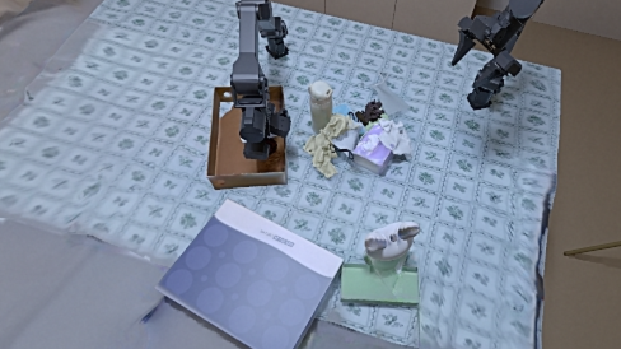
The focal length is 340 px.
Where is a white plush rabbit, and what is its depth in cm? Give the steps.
Location: (384, 254)
Endpoints: (376, 268), (398, 221)
Span in the image = sqrt((398 - 376)**2 + (268 - 221)**2) = 52 px
Physical span ~ 13.0 cm
Depth = focal length * physical span / span in the image = 340 * 13.0 / 52 = 85.0 cm
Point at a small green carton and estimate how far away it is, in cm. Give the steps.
Location: (358, 288)
Endpoints: (341, 282), (418, 286)
Span in the image = sqrt((418 - 341)**2 + (286 - 282)**2) = 77 px
Physical span ~ 19.1 cm
Depth = focal length * physical span / span in the image = 340 * 19.1 / 77 = 84.3 cm
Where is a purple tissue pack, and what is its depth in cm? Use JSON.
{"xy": [376, 158], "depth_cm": 98.7}
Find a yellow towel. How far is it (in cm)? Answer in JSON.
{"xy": [336, 121], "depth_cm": 100.3}
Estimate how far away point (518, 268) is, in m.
0.901
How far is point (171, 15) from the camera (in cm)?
132.7
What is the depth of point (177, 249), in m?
0.895
